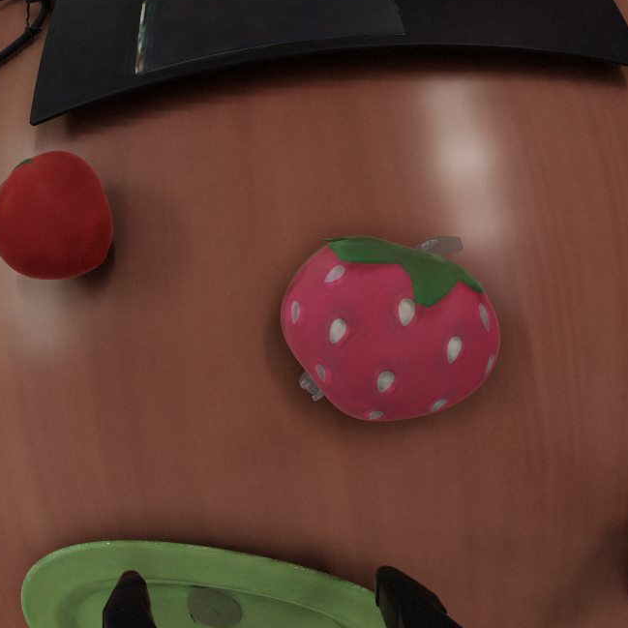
Q: Left or right: which way must the jaws travel to line up with the red strawberry at 73,220?
A: left
Q: How deep is the suction cup at 201,599 relative to the fingertips, in the gripper's pointing direction?
A: approximately 0.041 meters
Q: Teleop check: in the wrist view, should I jog up or down to line up with the red strawberry at 73,220, and how far?
A: 0.117 meters up
Q: Which direction and how far sideways to align the fingertips with the suction cup at 201,599?
A: 0.061 meters to the left
Q: Horizontal alignment with the spot at pixel 621,125 requires moving which way, left or right?
A: right
Q: What's the approach distance from the fingertips to the red strawberry at 73,220?
A: approximately 0.006 meters
Q: Distance, please: fingertips to the spot at pixel 615,318.
A: approximately 0.170 meters
Q: What vertical offset, in the gripper frame, lies between the suction cup at 201,599 and the gripper's approach axis?
A: 0.050 meters down
